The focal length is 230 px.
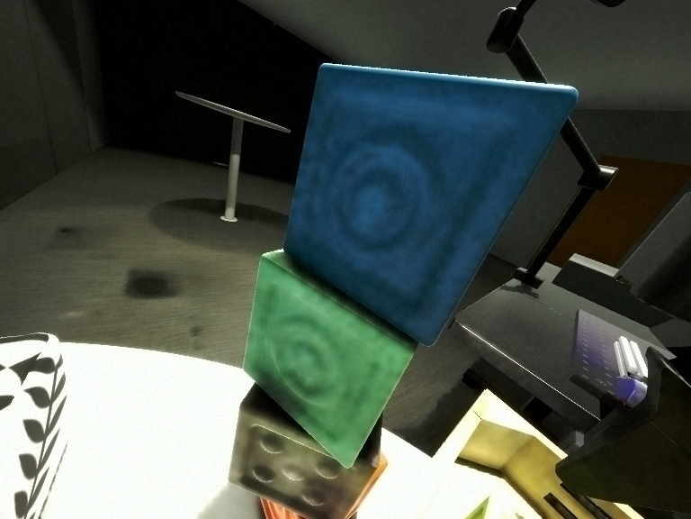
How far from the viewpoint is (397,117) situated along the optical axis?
0.050 metres

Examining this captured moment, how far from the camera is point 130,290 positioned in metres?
1.184

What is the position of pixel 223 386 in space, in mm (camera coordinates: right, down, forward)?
(-101, 105, 192)

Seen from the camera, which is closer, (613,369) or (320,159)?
(320,159)

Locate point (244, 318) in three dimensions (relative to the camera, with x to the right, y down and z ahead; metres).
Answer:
(-0.540, 0.314, 1.237)

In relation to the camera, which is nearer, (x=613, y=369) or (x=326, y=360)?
(x=326, y=360)

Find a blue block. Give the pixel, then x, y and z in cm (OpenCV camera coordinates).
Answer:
(371,153), at (0.6, -2.5, 5.4)

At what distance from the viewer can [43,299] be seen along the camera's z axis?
1000 mm

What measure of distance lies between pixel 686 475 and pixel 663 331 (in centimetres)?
6.0

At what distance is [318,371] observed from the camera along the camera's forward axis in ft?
0.234

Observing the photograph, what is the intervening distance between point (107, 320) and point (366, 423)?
140.9cm

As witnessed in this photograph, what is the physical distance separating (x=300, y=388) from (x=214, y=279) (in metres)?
1.599

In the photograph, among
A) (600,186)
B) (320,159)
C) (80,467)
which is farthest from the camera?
(600,186)

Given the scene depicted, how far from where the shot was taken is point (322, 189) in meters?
0.064

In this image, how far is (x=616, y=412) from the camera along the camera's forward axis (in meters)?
0.241

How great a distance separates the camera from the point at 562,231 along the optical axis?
0.548 metres

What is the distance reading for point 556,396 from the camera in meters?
0.281

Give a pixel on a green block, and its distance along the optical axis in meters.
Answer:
(298, 323), 0.071 meters

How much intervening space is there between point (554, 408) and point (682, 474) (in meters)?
0.240
